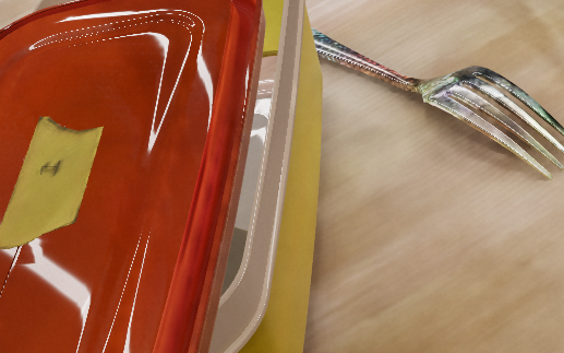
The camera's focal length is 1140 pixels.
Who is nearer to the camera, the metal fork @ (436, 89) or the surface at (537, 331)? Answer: The surface at (537, 331)
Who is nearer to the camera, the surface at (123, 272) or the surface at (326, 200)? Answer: The surface at (123, 272)
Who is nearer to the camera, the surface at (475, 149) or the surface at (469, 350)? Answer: The surface at (469, 350)
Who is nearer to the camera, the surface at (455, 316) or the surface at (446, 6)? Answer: The surface at (455, 316)
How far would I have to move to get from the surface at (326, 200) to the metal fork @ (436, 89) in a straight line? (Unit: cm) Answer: 6.1 cm
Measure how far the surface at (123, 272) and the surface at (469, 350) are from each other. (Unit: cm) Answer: 11.9 cm
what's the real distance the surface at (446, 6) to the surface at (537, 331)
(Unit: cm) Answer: 21.0 cm
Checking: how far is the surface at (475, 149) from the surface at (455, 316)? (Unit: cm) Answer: 8.7 cm
